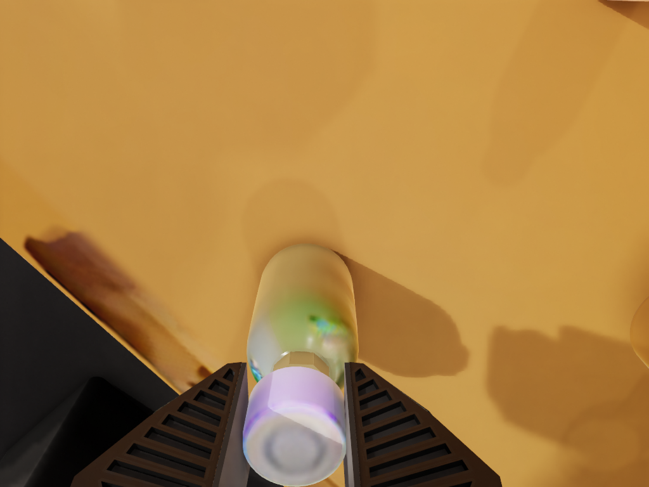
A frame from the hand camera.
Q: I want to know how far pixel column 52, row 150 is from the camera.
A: 24.2 centimetres
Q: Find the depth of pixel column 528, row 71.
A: 23.2 centimetres
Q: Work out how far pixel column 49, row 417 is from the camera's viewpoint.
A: 76.4 centimetres
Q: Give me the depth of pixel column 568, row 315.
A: 26.7 centimetres
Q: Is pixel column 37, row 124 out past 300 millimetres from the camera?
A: no
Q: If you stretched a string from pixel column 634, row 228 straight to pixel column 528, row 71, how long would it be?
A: 7.7 centimetres
